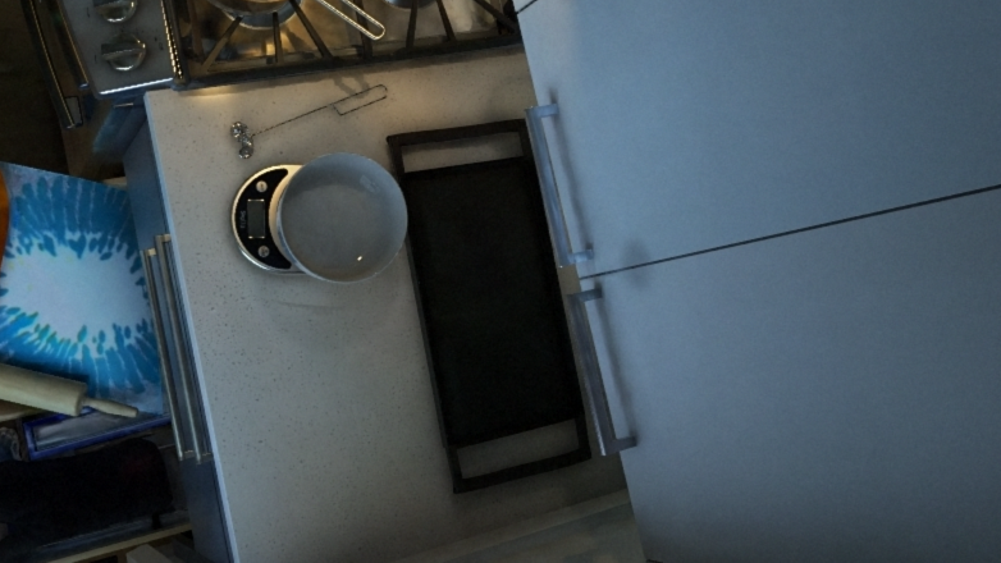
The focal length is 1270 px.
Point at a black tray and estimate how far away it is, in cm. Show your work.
Pixel: (479, 243)
Endpoints: (456, 126), (522, 478)
Size in pixels = sqrt((522 - 456)^2 + (478 - 126)^2) = 358 px
True size: about 52.2 cm
Depth = focal length * true size / size in pixels = 1270 * 52.2 / 358 = 185.2 cm
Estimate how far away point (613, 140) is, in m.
1.27
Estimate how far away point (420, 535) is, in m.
1.77
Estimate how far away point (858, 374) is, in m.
0.99
